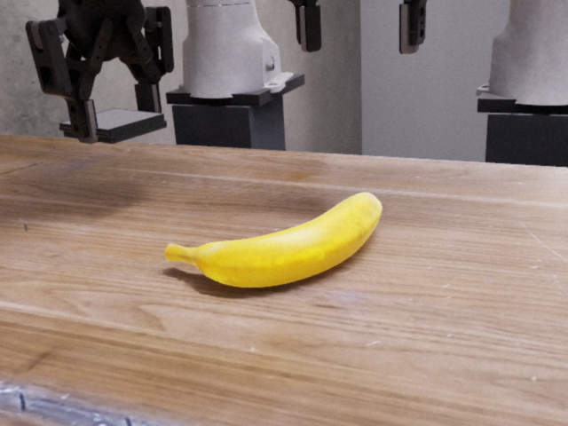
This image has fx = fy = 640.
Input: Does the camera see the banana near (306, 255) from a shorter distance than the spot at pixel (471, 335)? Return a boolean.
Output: False
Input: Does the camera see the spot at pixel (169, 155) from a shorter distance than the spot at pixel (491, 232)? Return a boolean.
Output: False
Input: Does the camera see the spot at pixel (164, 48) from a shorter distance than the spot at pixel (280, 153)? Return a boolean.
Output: True
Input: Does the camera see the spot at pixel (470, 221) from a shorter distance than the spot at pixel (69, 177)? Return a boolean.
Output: True
